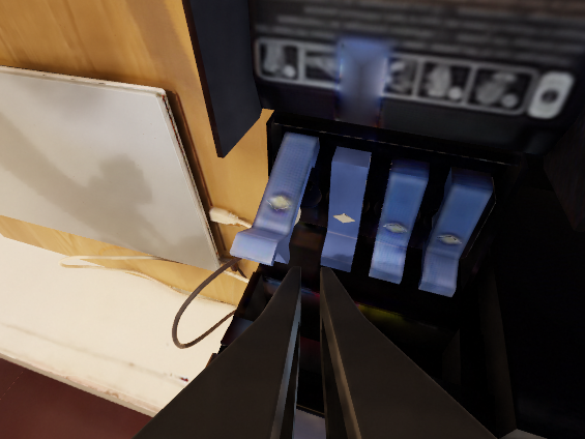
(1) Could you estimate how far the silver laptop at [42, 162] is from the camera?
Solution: 37.4 cm, roughly.
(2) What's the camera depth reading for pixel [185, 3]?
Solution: 6.1 cm, roughly.
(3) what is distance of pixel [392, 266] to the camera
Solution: It's roughly 12.7 cm from the lens.
